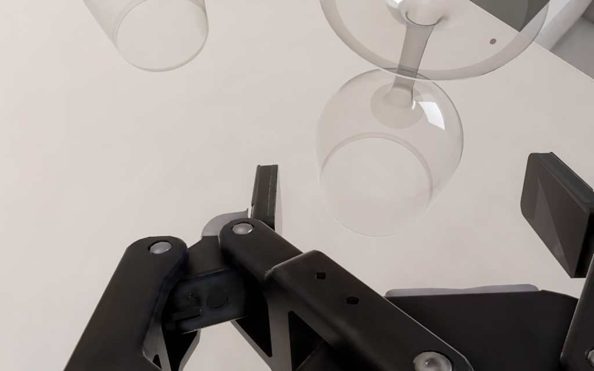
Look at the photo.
**Give me the fingertip distance to the surface at (x=161, y=92). (in metres) Number only.**
0.147

**Identify whether the surface at (x=495, y=181) is left or right of the gripper in the image.**
right

**how far forward along the gripper's pointing direction is the surface at (x=388, y=266) relative to the finger tips
(in metres) Number only.**
0.030

**Estimate how much forward motion is left before the fingertips draw level with the surface at (x=495, y=181). (in metres) Number only.**
0.060

**So if I just push forward from here, do I pass within 0.04 m of the surface at (x=388, y=266)? True or false?**
False.

**How far above or below the gripper's pointing line is the surface at (x=495, y=181) in the wrist camera image? (in metres) Number only. Use signs: + is down.**
0.032

